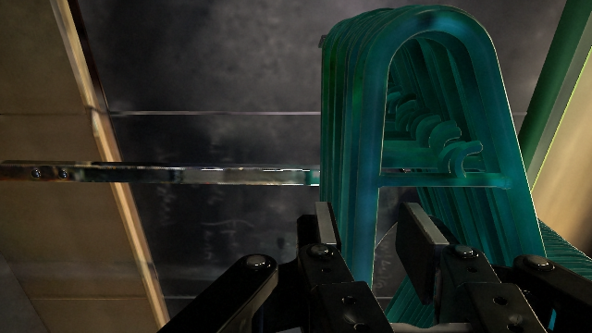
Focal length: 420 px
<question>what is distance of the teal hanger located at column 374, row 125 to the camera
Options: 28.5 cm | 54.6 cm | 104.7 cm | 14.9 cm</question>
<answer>14.9 cm</answer>
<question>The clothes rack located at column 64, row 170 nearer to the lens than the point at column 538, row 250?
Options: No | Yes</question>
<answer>No</answer>
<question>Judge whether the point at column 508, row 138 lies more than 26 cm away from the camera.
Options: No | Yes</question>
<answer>No</answer>
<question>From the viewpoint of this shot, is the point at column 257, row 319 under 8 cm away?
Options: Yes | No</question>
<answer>No</answer>
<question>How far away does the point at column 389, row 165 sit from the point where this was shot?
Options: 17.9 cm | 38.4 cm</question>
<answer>17.9 cm</answer>
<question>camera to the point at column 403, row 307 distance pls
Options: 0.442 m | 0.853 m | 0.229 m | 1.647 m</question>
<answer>0.442 m</answer>
